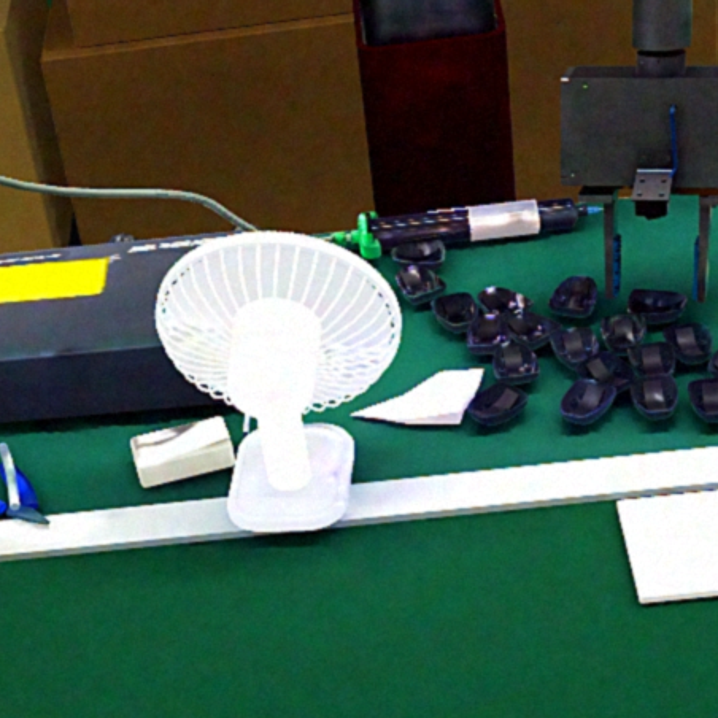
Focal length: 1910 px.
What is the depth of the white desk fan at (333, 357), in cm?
141.2
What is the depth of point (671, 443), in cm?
139.1
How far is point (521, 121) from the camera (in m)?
2.988
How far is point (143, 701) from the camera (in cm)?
126.7
